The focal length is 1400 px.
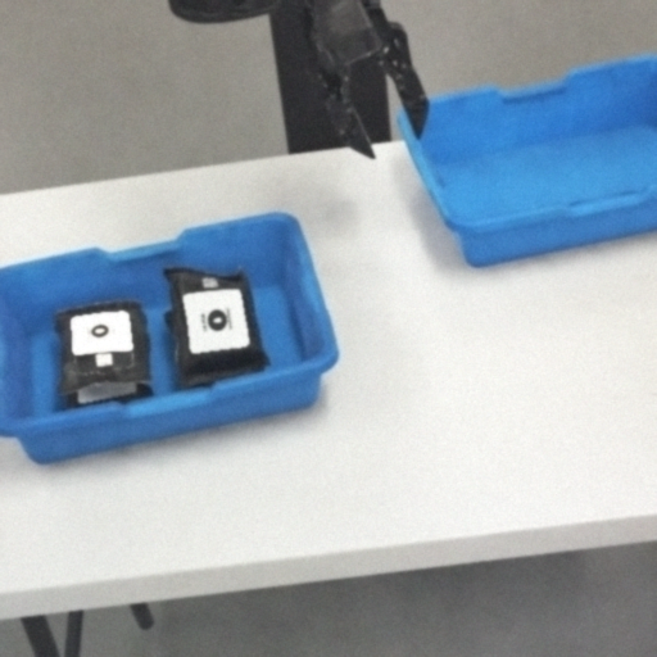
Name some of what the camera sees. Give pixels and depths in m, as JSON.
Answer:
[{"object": "black packet", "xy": [107, 329], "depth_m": 1.344}]

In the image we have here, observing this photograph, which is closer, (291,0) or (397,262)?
(397,262)

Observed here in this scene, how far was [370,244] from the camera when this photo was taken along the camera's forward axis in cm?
149.4

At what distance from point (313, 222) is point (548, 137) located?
0.290m

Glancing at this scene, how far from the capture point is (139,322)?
1.365m

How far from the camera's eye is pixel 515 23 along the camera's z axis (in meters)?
3.279

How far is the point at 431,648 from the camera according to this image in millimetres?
2005

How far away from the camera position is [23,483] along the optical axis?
1284mm

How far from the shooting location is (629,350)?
1332mm

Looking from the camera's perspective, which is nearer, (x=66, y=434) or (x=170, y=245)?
(x=66, y=434)

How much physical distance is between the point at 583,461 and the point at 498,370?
0.139 metres

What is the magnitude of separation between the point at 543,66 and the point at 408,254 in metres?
1.776

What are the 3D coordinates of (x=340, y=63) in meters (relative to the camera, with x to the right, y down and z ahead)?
(0.011, -0.232, 1.227)

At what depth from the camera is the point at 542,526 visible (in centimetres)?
118.6

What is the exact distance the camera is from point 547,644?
78.38 inches

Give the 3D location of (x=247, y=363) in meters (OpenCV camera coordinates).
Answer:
(-0.077, 0.033, 1.324)

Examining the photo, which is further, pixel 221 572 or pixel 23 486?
pixel 23 486

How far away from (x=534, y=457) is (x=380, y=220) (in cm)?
38.6
